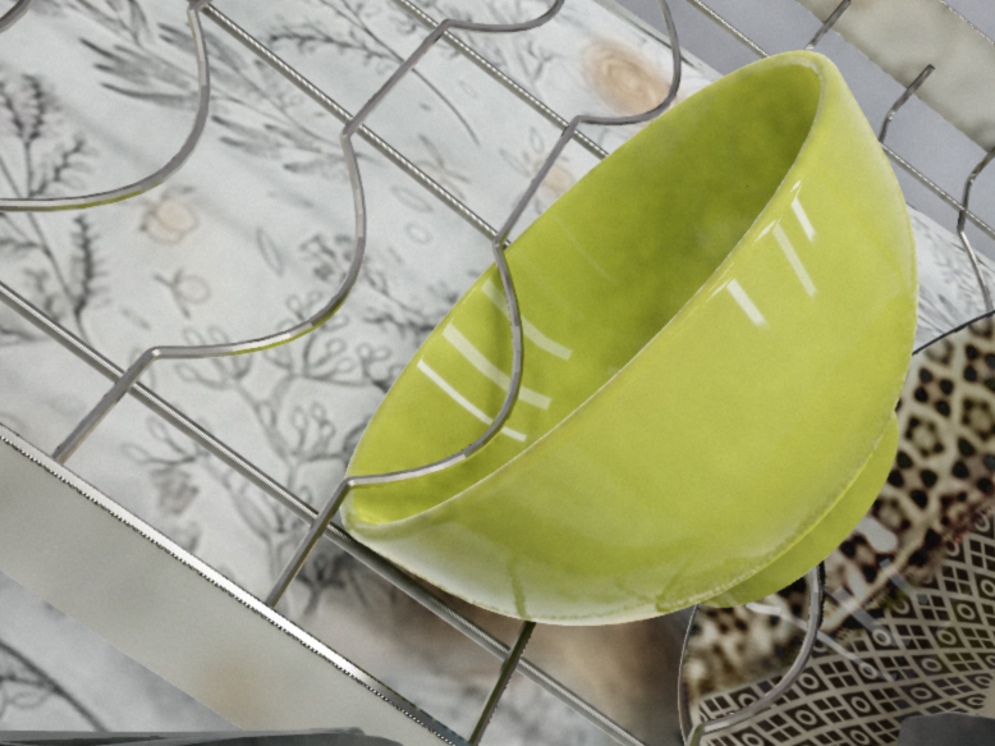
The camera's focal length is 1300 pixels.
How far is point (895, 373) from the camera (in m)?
0.202
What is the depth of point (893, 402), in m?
0.207
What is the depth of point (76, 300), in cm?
26.5
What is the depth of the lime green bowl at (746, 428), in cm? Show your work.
Real size ≈ 9.3 cm
Edge pixels: (531, 621), (861, 110)
Apparent size = sqrt((861 - 531)^2 + (621 - 110)^2) = 608 px
Distance from the camera = focal length * real size / apparent size = 1300 * 9.3 / 608 = 19.9 cm
